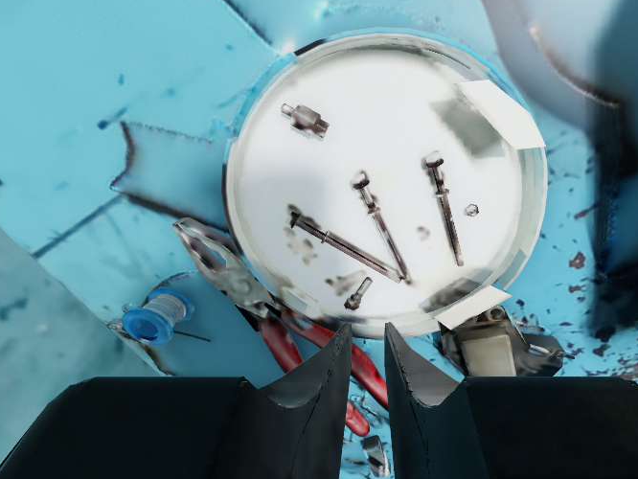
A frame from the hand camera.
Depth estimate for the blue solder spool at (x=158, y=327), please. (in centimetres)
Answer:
22.1 cm.
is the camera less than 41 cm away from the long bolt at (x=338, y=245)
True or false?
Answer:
True.
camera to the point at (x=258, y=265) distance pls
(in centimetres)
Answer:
20.3 cm.
